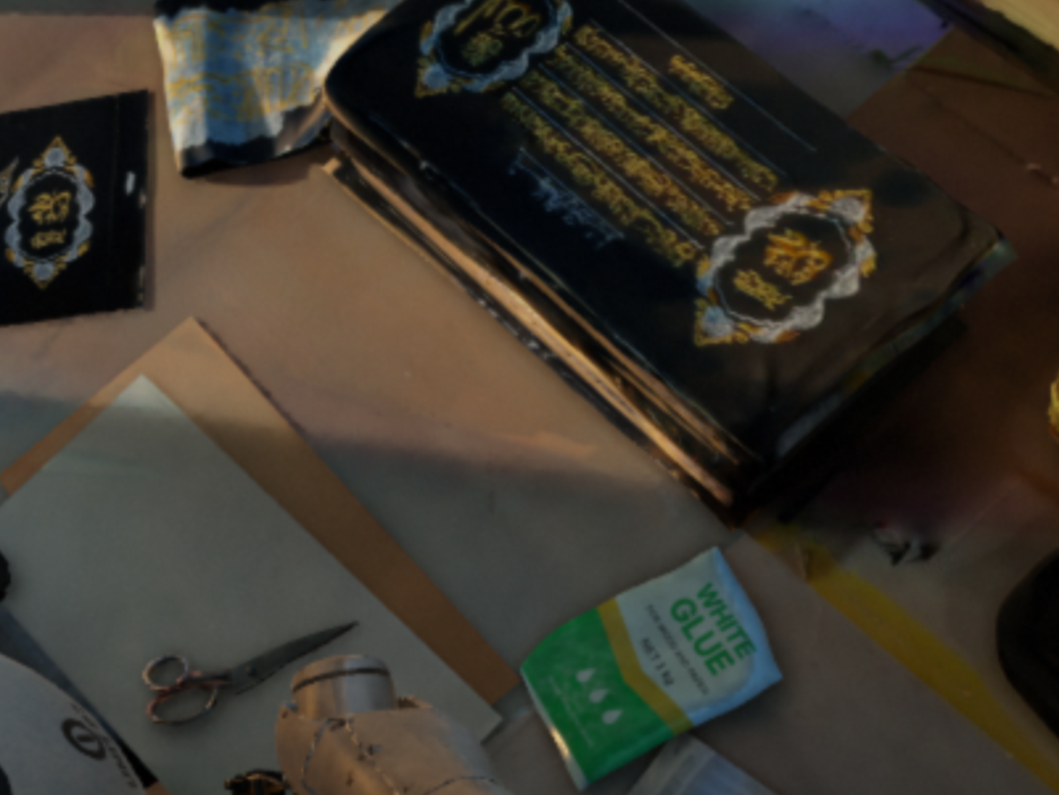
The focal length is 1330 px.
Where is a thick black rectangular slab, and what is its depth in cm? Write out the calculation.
Location: (709, 302)
Edge pixels: (557, 300), (760, 58)
Apparent span = √((760 − 557)² + (300 − 58)²) = 316 px
Real span ≈ 29.9 cm
Distance = focal length × real span ÷ apparent span = 1330 × 29.9 ÷ 316 = 125.8 cm
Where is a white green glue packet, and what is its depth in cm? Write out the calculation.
Location: (637, 664)
Edge pixels: (544, 722), (755, 608)
Apparent span = √((755 − 544)² + (722 − 608)²) = 240 px
Real span ≈ 21.5 cm
Distance = focal length × real span ÷ apparent span = 1330 × 21.5 ÷ 240 = 119.1 cm
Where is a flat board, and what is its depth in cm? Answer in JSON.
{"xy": [371, 550], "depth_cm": 131.1}
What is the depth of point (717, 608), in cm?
119.7
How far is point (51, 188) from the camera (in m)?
1.526
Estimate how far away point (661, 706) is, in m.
1.179
